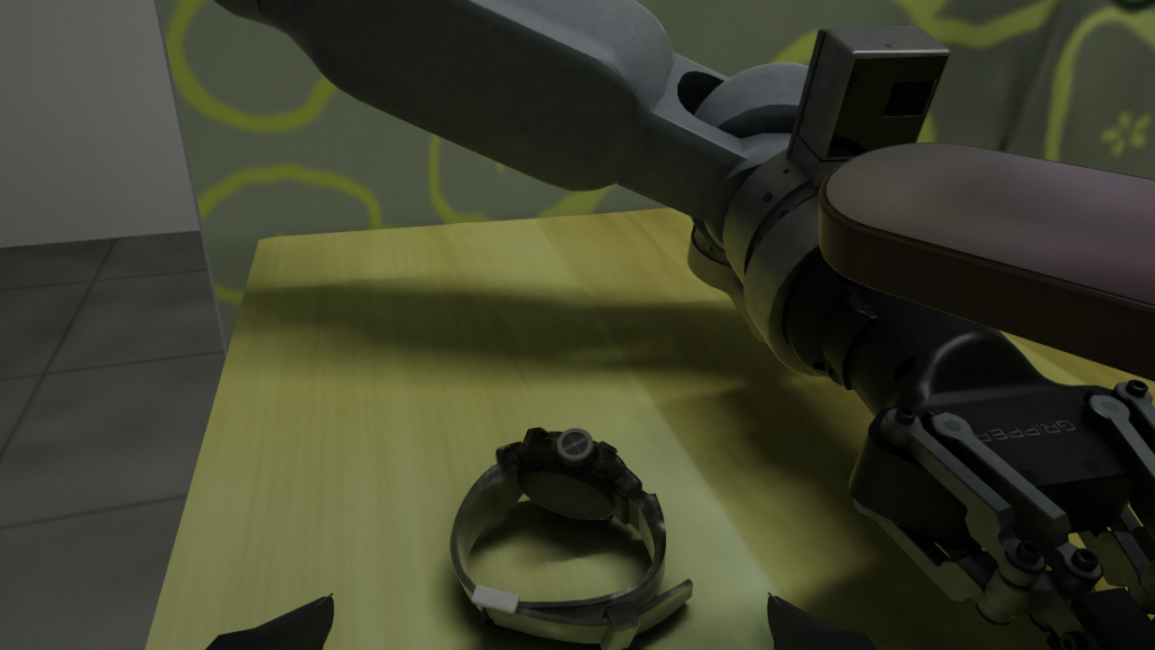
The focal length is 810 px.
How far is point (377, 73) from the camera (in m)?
0.354
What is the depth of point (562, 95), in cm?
34.3
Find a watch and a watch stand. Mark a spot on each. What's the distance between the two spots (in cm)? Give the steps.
Watch: pixel (539, 468), depth ≈ 27.9 cm
Watch stand: pixel (1081, 268), depth ≈ 15.4 cm
Gap in the image plane ≈ 12.5 cm
Depth gap = 27.9 − 15.4 = 12.5 cm
Straight-line distance = √(gap in the image plane² + depth gap²) = √(12.5² + 12.5²) = 17.7 cm
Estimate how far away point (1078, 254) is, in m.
0.158
